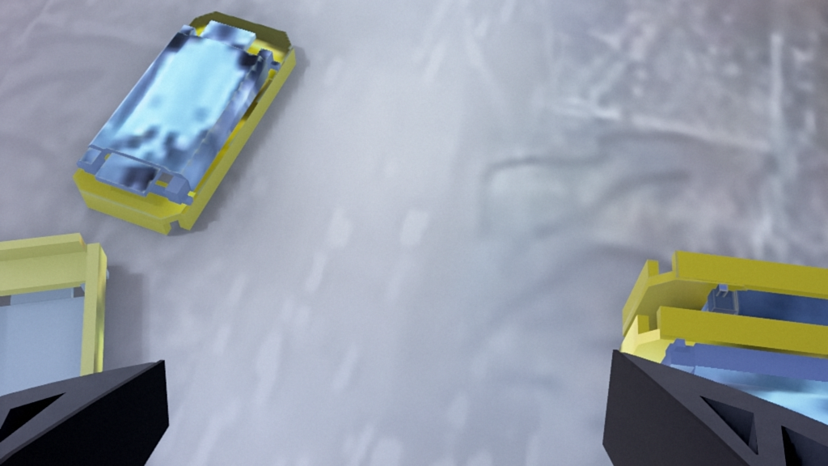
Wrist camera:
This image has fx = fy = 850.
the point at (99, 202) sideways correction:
0.064m to the left
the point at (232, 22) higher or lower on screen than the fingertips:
higher
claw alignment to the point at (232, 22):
0.040m to the left, 0.044m up
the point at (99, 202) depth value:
0.186m
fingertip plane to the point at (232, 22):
0.113m
